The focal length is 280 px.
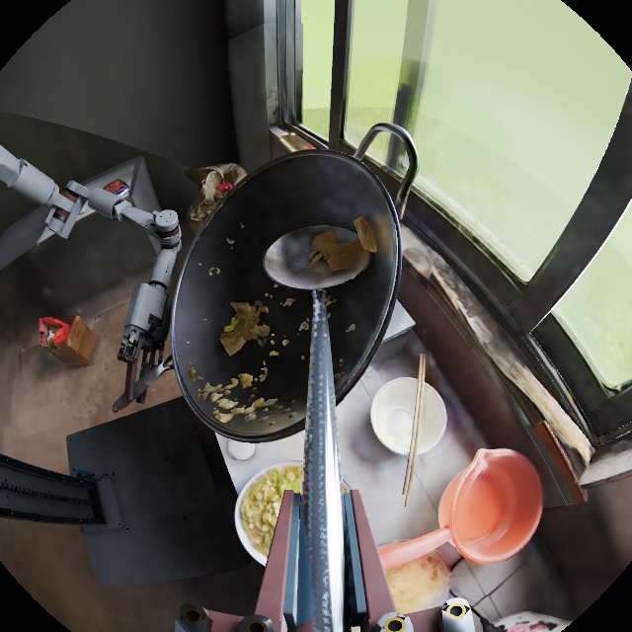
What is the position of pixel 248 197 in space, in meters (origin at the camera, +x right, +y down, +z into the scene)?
(-0.105, -0.183, 0.391)

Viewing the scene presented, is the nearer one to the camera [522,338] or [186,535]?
[522,338]

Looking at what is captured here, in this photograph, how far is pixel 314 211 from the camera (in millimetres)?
379

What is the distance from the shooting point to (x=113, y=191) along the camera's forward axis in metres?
1.028

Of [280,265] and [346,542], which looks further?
[280,265]

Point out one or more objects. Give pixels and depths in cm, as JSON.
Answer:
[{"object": "pink plastic dipper", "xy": [494, 487], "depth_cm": 35.5}, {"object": "batten", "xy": [544, 403], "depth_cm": 30.5}, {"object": "window", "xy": [444, 267], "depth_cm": 48.1}, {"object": "long steel ladle", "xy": [327, 508], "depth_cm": 9.0}]

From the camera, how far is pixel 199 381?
1.145 feet

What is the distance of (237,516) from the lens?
0.317 m

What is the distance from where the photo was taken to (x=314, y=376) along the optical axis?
16.5cm

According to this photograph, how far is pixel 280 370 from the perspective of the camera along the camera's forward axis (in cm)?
36.3

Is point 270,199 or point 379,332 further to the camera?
point 270,199

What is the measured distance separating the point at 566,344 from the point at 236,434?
0.507 metres

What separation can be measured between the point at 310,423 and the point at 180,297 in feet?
1.162

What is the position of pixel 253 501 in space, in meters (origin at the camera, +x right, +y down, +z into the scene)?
(-0.093, 0.275, 0.338)

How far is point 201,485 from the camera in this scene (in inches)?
24.88

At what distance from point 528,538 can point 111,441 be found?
1.097 meters

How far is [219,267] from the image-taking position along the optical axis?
1.427ft

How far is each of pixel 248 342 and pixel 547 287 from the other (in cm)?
47.1
